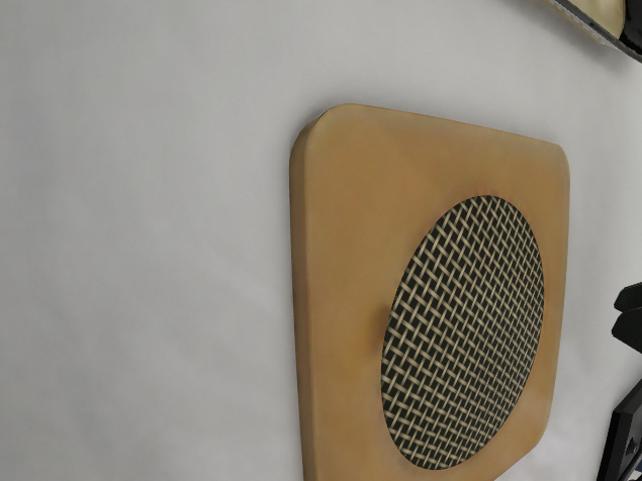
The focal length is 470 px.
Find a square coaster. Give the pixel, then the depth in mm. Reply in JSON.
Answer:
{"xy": [390, 449], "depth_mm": 133}

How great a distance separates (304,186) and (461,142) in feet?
0.20

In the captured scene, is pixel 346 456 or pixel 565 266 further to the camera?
pixel 565 266

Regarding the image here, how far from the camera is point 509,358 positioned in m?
0.17

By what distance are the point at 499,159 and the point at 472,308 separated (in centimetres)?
5.4

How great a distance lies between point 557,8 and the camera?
19.1cm

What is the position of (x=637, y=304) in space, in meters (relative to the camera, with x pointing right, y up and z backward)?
(0.168, -0.031, -0.206)

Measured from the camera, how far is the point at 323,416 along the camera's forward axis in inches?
4.55

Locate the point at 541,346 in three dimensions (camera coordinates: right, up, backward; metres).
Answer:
(0.099, -0.047, -0.190)

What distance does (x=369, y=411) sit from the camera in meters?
0.13

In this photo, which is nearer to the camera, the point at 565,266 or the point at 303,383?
the point at 303,383

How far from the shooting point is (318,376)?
0.11 metres

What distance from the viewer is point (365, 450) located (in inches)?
4.97

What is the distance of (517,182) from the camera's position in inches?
6.47

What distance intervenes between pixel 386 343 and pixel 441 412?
0.137 ft

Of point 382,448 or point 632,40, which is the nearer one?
point 382,448

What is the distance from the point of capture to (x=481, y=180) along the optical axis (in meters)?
0.15

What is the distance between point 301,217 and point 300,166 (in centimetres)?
1.2
